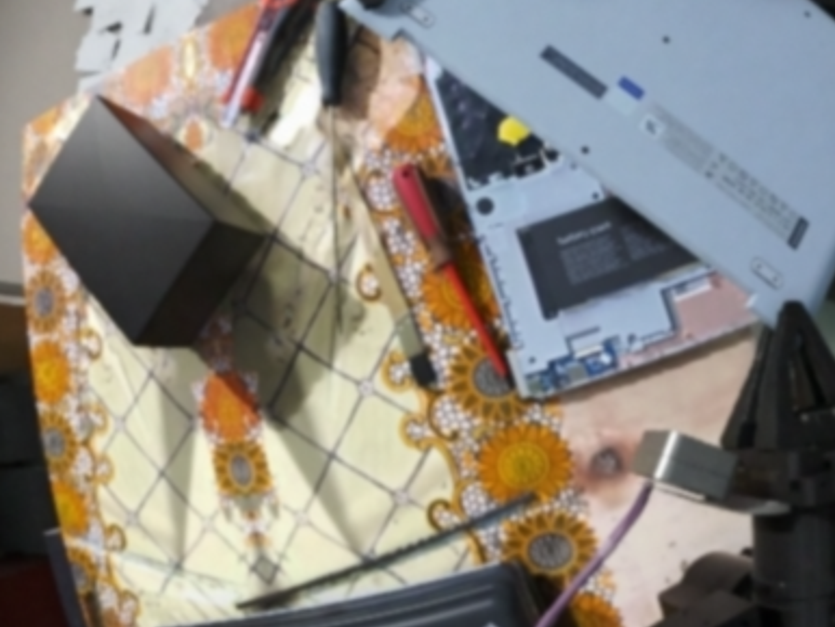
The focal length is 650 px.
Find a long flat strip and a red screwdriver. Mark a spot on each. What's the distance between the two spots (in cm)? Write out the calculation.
Long flat strip: pixel (401, 325), depth ≈ 50.7 cm
Red screwdriver: pixel (420, 208), depth ≈ 49.7 cm
Difference across the image ≈ 9.4 cm
Depth difference = 50.7 − 49.7 = 1.0 cm
Straight-line distance = √(difference across the image² + depth difference²) = √(9.4² + 1.0²) = 9.5 cm
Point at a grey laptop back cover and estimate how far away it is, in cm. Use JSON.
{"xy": [745, 143], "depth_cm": 34.9}
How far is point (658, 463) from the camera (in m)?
0.270
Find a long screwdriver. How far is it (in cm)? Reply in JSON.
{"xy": [338, 35], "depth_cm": 53.5}
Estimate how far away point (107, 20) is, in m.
1.709
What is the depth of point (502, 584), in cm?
41.6
